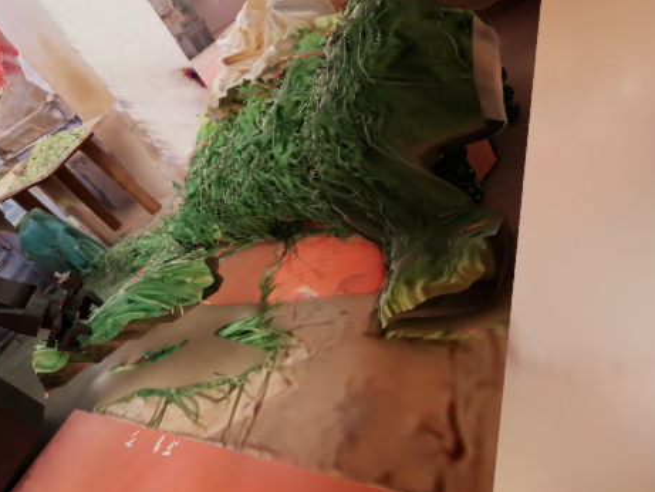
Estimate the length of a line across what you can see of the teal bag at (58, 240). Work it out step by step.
Real size ≈ 16.4 cm
Opposite edges: (46, 267), (67, 222)
Size in pixels = sqrt((67 - 46)^2 + (267 - 222)^2) = 50 px
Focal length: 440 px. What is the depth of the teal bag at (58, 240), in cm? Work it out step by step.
Distance from the camera = focal length * real size / size in pixels = 440 * 16.4 / 50 = 144.3 cm
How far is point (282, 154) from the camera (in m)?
0.881
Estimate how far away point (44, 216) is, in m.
1.393
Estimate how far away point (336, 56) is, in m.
0.815
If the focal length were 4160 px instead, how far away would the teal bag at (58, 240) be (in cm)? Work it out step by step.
Distance from the camera = focal length * real size / size in pixels = 4160 * 16.4 / 50 = 1364.5 cm
